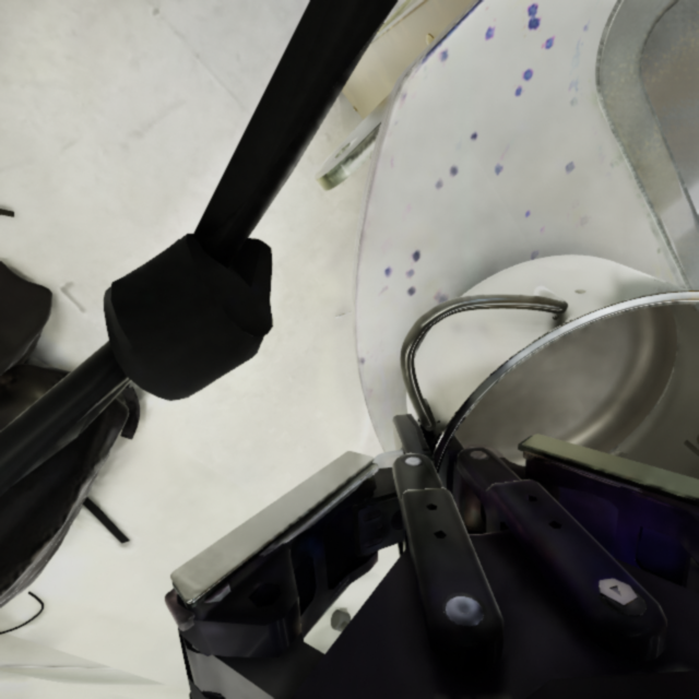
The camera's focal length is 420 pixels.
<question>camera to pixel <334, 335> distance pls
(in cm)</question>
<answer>82cm.</answer>
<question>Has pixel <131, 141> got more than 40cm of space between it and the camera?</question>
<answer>Yes.</answer>
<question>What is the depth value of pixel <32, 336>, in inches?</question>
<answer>26in.</answer>
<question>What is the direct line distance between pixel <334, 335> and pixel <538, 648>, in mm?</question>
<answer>763mm.</answer>
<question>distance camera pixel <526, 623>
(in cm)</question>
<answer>7cm.</answer>
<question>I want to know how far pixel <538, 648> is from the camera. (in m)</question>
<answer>0.07m.</answer>
